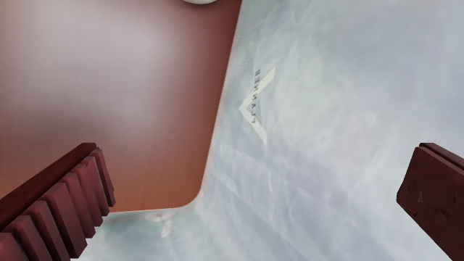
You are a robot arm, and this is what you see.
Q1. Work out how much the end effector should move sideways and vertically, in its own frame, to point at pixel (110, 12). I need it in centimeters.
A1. Left by 17.8cm, up by 6.4cm.

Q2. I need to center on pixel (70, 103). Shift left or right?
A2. Left.

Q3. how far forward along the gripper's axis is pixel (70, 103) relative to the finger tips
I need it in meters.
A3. 0.246m.

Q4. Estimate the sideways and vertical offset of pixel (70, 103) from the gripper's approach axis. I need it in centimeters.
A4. Left by 23.4cm, down by 5.2cm.

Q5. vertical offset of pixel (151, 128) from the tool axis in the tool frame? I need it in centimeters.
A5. Down by 11.1cm.

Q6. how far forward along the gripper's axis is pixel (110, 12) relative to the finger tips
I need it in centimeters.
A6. 29.7cm.

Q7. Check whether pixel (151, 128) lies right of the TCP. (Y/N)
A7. N.

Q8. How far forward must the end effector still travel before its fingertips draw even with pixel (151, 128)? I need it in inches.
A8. 11.5in.

